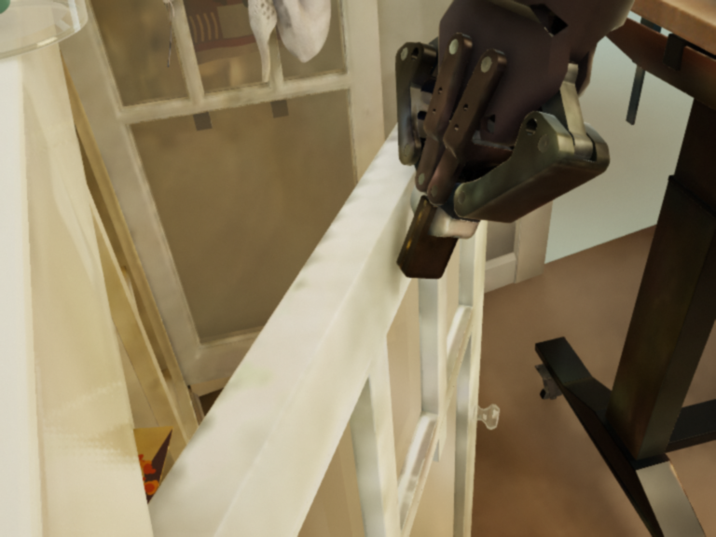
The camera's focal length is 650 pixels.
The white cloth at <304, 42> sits 37.7 in from the camera.
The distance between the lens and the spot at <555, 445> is 52.6 in.
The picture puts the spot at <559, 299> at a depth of 66.1 in.
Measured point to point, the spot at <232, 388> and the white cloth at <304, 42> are 32.7 in apart.
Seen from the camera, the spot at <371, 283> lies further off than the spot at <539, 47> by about 1.8 in.
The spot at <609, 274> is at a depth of 68.6 in.
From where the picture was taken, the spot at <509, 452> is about 52.3 in away.
